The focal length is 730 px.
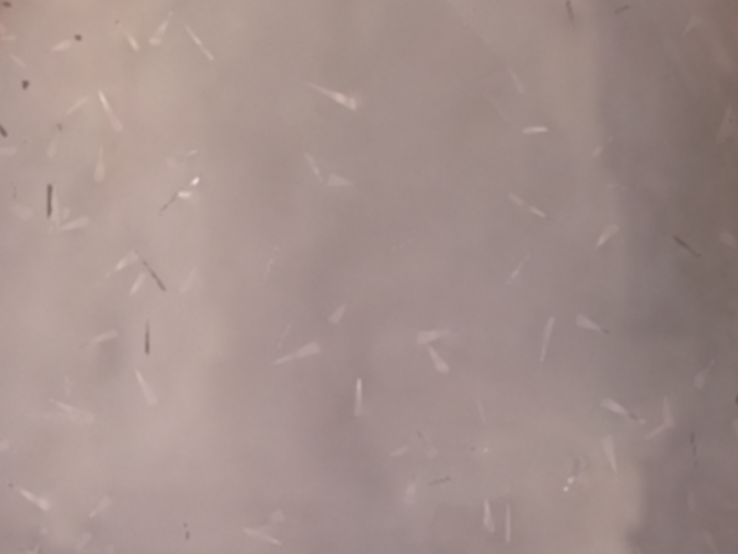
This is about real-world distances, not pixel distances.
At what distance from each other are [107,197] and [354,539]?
1.7cm

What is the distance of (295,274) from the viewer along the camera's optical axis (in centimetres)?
2.8

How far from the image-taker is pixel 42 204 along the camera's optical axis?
0.03 meters

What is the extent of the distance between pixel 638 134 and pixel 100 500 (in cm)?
2.6

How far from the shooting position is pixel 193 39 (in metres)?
0.03

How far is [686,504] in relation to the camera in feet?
0.10

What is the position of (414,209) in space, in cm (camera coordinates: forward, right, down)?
(2.9, 0.2, -0.3)

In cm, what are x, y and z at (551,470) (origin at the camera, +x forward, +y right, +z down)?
(2.9, 0.7, 0.8)

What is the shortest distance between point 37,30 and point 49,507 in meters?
0.02

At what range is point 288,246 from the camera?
2.9cm

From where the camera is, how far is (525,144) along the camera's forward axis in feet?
0.10

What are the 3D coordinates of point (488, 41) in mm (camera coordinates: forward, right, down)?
(30, 4, -9)

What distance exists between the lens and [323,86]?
2.9cm

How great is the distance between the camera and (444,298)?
1.12 inches

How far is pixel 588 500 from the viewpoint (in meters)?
0.03
